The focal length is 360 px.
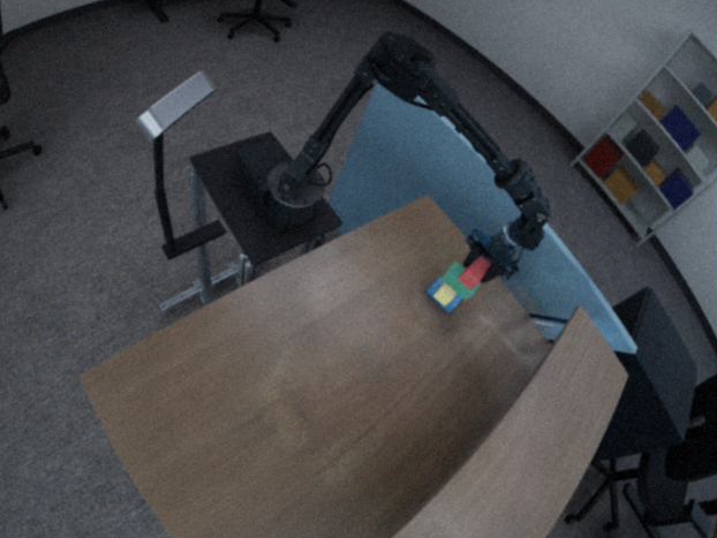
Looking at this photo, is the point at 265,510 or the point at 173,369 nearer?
the point at 265,510

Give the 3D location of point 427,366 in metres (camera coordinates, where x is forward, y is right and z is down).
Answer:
(0.609, 0.121, 0.173)

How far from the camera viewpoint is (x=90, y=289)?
1131 mm

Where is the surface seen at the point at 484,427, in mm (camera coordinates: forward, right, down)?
(581, 230, 289)

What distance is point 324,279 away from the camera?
632 millimetres

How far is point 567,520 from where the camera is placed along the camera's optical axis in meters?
1.198

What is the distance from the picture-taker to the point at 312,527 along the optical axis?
421 mm

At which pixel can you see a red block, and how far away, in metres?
[480, 270], 0.576 metres

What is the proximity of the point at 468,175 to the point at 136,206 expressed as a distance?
135.7 centimetres

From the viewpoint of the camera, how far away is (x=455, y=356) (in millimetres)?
637

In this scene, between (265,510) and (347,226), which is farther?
(347,226)

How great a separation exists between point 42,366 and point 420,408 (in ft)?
4.348

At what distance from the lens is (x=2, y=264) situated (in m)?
1.008

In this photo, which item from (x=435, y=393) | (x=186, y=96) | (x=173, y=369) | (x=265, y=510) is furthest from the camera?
(x=435, y=393)

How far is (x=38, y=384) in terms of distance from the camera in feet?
2.915

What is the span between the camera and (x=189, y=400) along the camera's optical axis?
1.511 feet

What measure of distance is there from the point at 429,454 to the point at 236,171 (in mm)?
632

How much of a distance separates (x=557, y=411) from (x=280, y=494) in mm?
447
